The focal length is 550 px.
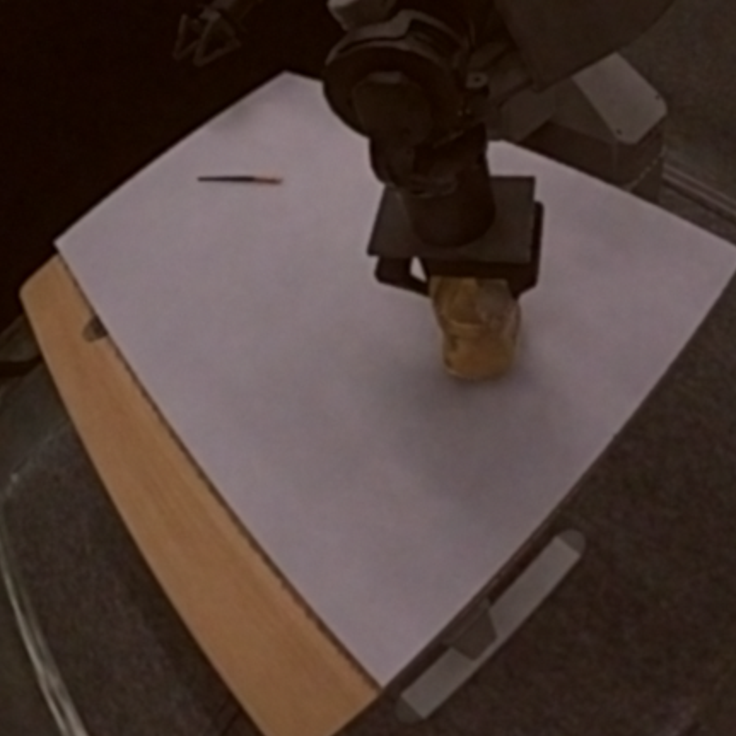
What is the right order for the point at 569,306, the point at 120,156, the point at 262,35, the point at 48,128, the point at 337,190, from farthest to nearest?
the point at 262,35, the point at 120,156, the point at 48,128, the point at 337,190, the point at 569,306

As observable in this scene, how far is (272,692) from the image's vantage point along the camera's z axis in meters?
0.37

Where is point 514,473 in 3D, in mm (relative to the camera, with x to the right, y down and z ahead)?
(110, 79, 398)

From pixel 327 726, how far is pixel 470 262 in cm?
34.0

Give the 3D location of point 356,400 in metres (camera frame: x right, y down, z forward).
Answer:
(-0.010, 0.028, 0.470)

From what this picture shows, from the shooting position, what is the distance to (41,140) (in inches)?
52.22

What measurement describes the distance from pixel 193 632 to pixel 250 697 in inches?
2.95

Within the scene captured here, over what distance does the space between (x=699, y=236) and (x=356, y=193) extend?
0.39 meters

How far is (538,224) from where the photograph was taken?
0.34 m

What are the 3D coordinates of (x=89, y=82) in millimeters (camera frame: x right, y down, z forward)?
(-821, -834, 1330)

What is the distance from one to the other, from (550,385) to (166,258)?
1.595 feet

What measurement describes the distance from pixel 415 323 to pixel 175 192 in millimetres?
462

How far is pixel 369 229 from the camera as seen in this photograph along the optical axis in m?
0.59

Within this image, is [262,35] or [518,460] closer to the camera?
[518,460]

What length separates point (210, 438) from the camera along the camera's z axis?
0.49 meters

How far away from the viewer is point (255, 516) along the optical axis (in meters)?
0.43

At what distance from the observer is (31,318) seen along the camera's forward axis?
714 mm

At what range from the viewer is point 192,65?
157.6cm

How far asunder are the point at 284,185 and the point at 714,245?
0.51 metres

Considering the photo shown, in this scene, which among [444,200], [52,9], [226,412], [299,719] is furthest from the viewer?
[52,9]

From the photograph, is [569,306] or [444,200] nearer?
[444,200]

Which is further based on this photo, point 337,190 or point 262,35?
point 262,35

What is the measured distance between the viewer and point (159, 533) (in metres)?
0.47
